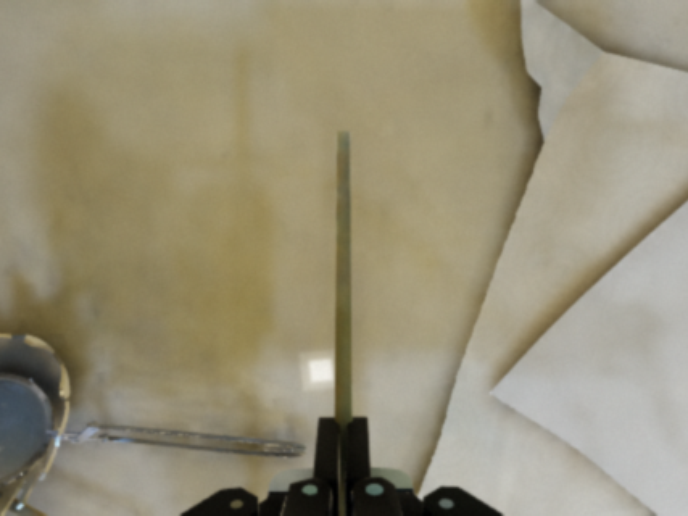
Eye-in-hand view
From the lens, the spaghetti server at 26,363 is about 25.0cm away.
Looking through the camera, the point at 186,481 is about 27.2cm away.
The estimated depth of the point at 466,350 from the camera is 25.3cm.
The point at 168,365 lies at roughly 25.9cm from the camera.
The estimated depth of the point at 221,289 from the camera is 25.1cm.
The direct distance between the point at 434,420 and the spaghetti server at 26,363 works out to 18.1cm.
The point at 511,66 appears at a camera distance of 22.9cm.
